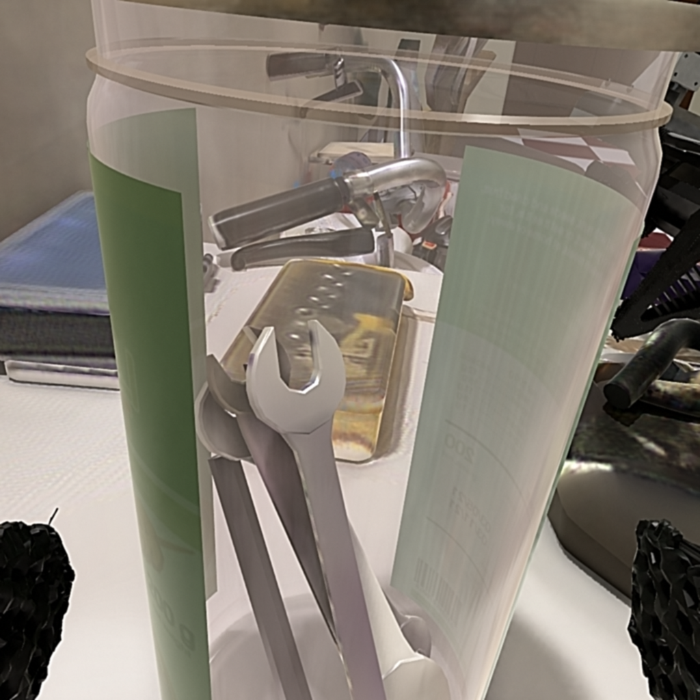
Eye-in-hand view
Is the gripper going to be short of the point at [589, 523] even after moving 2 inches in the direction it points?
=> Yes.
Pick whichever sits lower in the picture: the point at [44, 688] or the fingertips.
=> The point at [44, 688].
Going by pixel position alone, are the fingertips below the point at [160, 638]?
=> No.
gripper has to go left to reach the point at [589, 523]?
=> No.
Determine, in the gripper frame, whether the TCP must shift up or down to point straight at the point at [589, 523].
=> Down.
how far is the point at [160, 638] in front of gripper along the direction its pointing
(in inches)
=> 0.4 inches.
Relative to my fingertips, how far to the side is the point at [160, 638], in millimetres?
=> 37 millimetres left.
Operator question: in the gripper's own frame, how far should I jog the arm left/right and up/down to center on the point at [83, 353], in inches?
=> 5.1 inches left; 2.2 inches down.
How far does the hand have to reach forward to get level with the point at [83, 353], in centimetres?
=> 19.7 centimetres.
